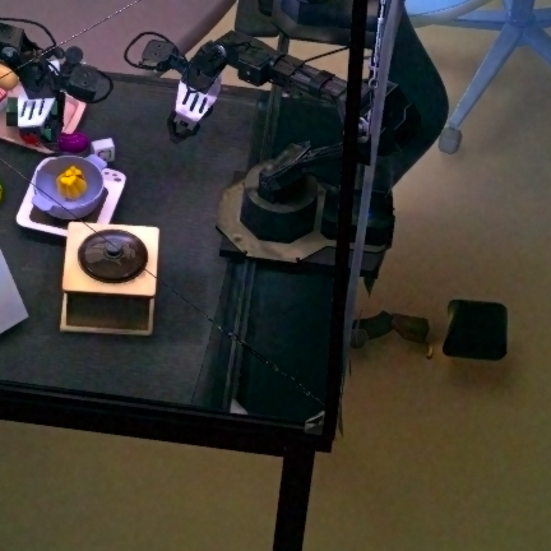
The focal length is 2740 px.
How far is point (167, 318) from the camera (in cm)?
453.4
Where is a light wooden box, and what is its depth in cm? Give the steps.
Location: (123, 300)
Opposite edges: (106, 335), (113, 224)
Size in the image = sqrt((113 - 106)**2 + (335 - 224)**2) = 111 px
Physical size ~ 18.3 cm
Distance = focal length * physical size / size in the image = 2740 * 18.3 / 111 = 451.7 cm
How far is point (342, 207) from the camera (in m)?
3.98
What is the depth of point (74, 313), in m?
4.47
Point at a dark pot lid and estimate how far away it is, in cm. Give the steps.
Location: (100, 259)
Opposite edges: (78, 256), (147, 256)
Size in the image = 147 - 78 = 69 px
Physical size ~ 11.3 cm
Distance = focal length * physical size / size in the image = 2740 * 11.3 / 69 = 448.7 cm
